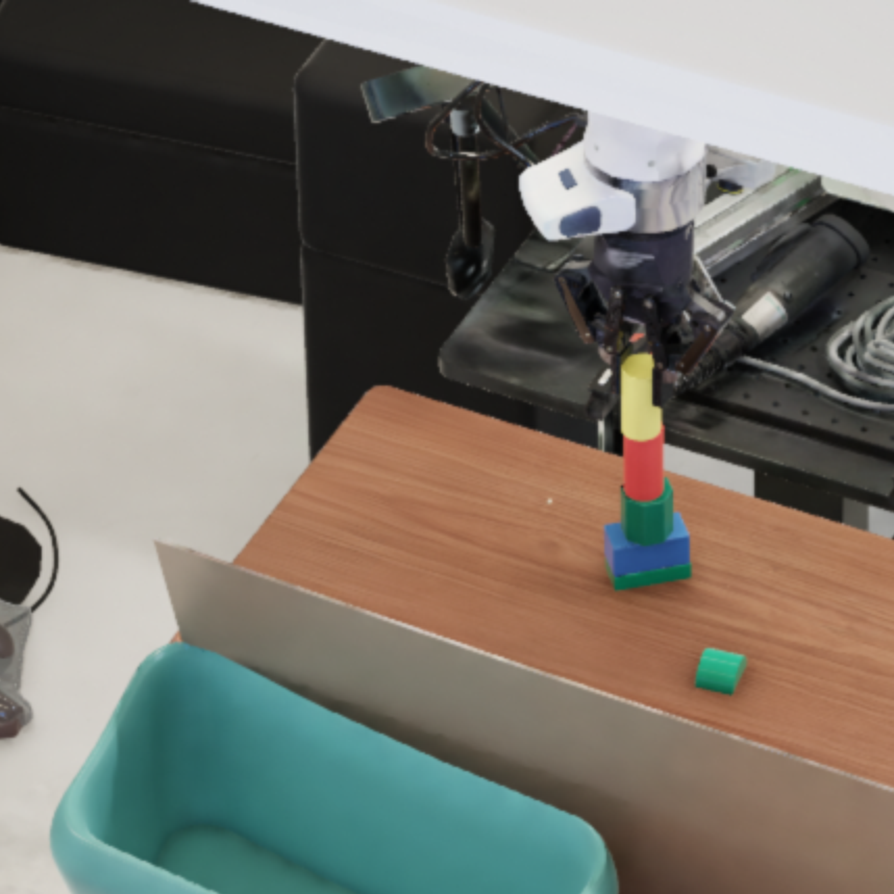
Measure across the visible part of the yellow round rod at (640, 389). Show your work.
True size ≈ 6.7 cm
Edge pixels: (640, 354), (640, 441)
Apparent size = 441 - 354 = 87 px
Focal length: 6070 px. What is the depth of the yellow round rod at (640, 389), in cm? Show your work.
Distance = focal length · true size / apparent size = 6070 · 6.7 / 87 = 467.5 cm
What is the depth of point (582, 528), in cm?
465.7
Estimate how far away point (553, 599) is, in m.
4.595
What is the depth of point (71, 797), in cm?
439.2
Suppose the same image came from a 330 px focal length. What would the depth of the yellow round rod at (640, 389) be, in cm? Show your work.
Distance = focal length · true size / apparent size = 330 · 6.7 / 87 = 25.4 cm
